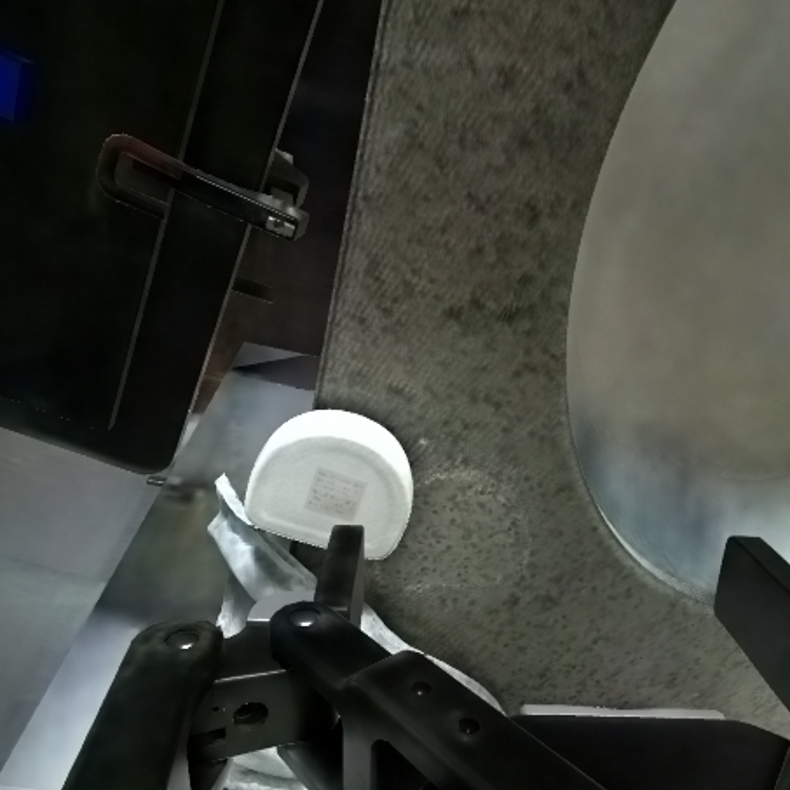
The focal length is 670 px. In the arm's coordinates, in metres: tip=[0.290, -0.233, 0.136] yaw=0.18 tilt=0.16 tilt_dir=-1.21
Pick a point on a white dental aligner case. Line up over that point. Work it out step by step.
White dental aligner case: at (367, 464)
Spot straight below the gripper: (468, 341)
Offset right in the picture ≈ -0.046 m
Offset up in the picture ≈ -0.050 m
Picture right, in the arm's axes = (cos(yaw), sin(yaw)) = (cos(0.18), sin(0.18)) = (0.984, 0.179)
Picture up, in the arm's axes = (-sin(yaw), cos(yaw)) = (-0.179, 0.984)
Move = offset right * picture right + offset up * picture up = -0.046 * (0.984, 0.179) + (-0.050) * (-0.179, 0.984) = (-0.036, -0.057) m
Target = tip + move = (0.290, -0.233) + (-0.036, -0.057) = (0.254, -0.290) m
Distance to move = sqrt((-0.036)^2 + (-0.057)^2) = 0.067 m
Lined up to begin with (within 0.02 m)? 0.067 >= 0.02, so no
